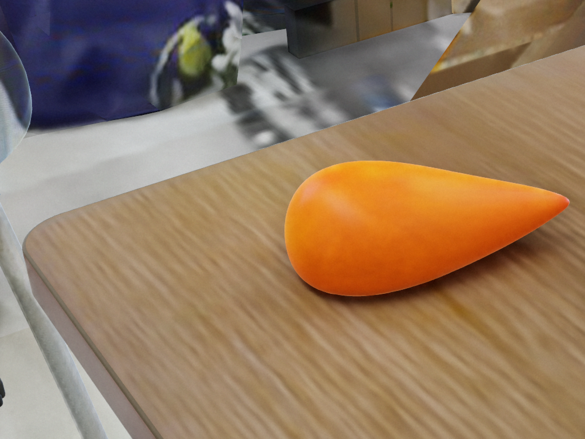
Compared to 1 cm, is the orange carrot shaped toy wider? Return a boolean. True
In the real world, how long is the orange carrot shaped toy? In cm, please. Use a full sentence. At full length, the orange carrot shaped toy measures close to 6.7 cm.
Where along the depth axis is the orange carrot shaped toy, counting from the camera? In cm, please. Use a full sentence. From the lens, the orange carrot shaped toy is about 32.7 cm away.
